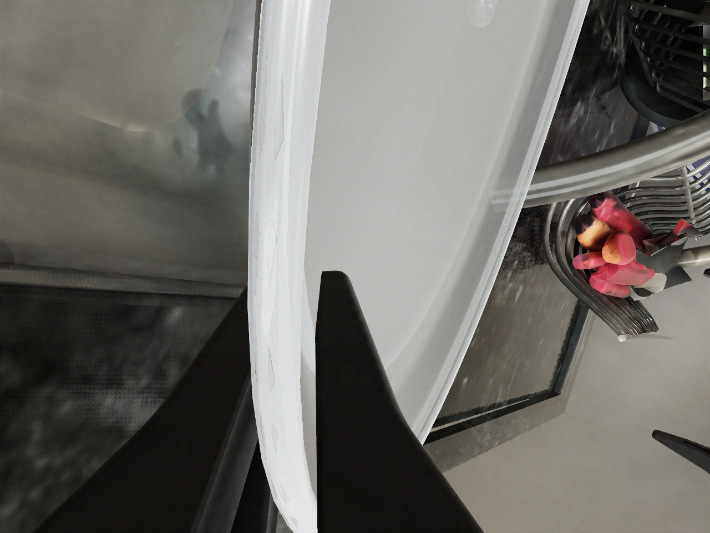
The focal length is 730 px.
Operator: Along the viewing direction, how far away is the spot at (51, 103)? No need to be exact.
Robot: 11 in
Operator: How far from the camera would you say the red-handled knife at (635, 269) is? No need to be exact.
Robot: 17 in
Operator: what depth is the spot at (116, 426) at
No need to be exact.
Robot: 7 in
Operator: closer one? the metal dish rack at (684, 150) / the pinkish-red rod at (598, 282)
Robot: the metal dish rack
